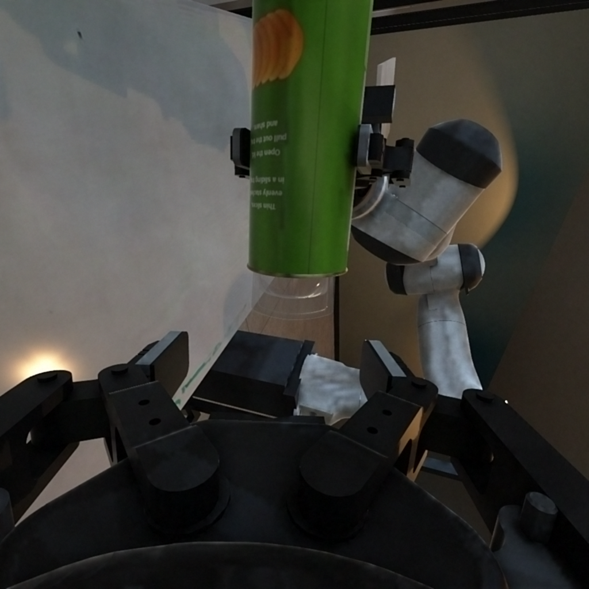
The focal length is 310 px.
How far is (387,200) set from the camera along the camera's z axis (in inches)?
15.12

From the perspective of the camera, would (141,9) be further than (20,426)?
Yes

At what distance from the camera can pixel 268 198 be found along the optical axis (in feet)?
0.587

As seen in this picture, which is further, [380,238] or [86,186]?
[380,238]

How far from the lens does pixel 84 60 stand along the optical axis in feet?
0.744

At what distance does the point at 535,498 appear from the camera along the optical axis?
0.062 metres

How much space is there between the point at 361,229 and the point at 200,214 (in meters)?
0.201

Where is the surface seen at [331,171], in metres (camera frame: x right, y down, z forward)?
(0.020, -0.068, 0.173)

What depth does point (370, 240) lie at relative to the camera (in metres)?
0.405

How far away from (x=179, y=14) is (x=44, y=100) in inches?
7.39

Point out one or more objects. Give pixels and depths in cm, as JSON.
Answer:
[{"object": "clear container", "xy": [314, 305], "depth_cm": 23.2}, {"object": "green chips container", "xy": [307, 163], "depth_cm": 16.9}]

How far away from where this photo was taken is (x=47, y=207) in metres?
0.215

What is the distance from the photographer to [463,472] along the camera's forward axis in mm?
95

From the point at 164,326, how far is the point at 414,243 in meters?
0.306

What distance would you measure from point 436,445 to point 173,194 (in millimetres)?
326

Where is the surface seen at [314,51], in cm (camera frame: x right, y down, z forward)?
(1.0, -11.9, 15.5)

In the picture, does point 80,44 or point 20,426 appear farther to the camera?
point 80,44

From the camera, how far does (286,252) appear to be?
0.182 metres
